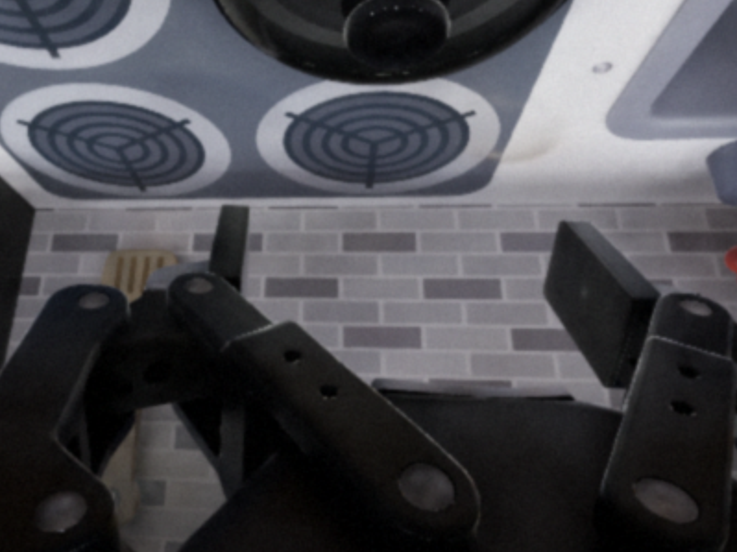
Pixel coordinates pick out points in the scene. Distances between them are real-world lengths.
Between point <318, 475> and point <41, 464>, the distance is 3.4 centimeters.
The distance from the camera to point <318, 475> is 8.3 centimeters.
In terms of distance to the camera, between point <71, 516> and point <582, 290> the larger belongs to point <582, 290>.
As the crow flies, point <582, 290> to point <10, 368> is 11.9 centimeters.
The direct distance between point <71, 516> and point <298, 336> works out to 3.9 centimeters.
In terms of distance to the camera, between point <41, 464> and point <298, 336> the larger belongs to point <298, 336>.
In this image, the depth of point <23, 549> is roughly 6.6 centimeters.
